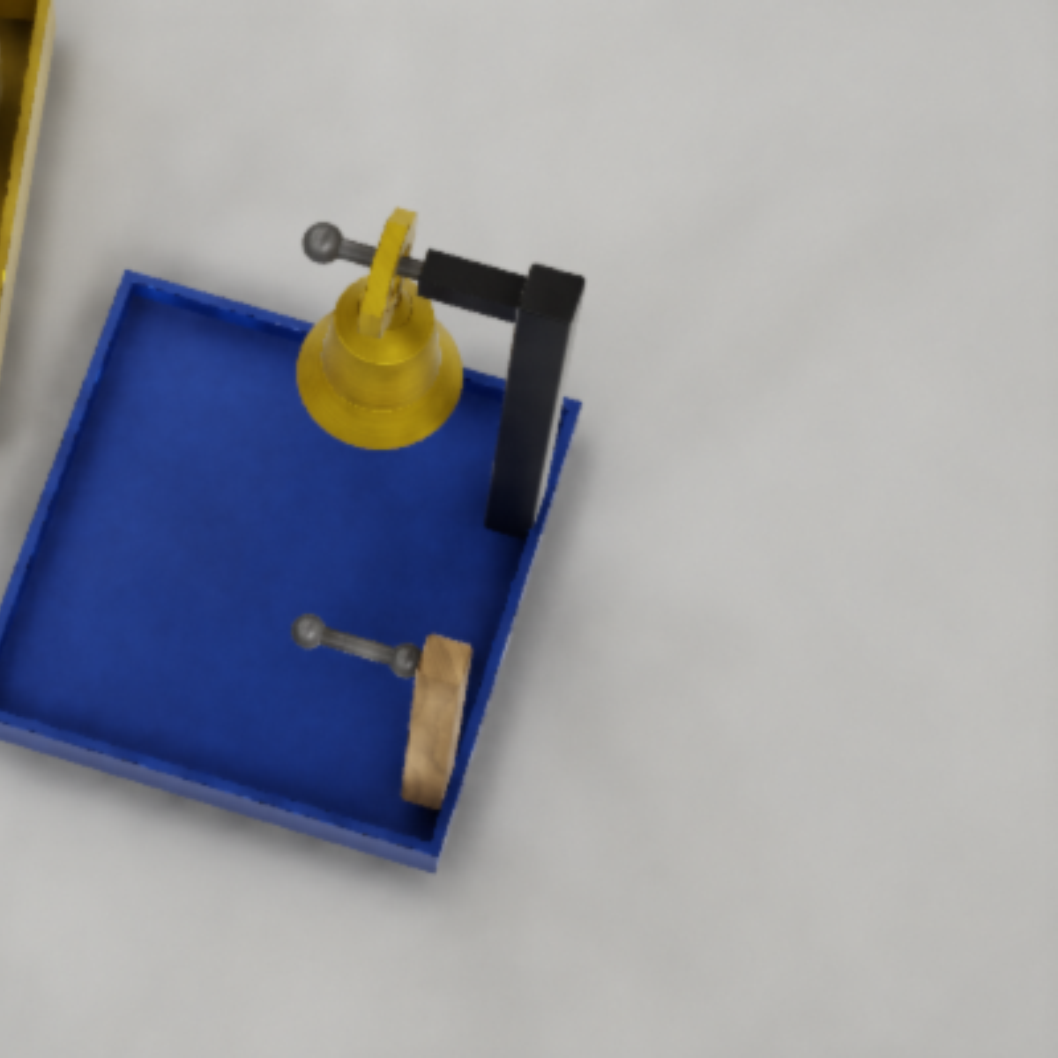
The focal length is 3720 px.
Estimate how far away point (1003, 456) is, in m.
0.904
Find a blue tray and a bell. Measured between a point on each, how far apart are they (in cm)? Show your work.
Blue tray: at (130, 601), depth ≈ 88.3 cm
Bell: at (368, 342), depth ≈ 81.0 cm
Offset in the image plane ≈ 7.9 cm
Depth offset = 88.3 - 81.0 = 7.3 cm
Total distance = √(offset in the image plane² + depth offset²) = √(7.9² + 7.3²) = 10.8 cm
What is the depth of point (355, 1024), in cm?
85.3
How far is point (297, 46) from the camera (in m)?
0.949
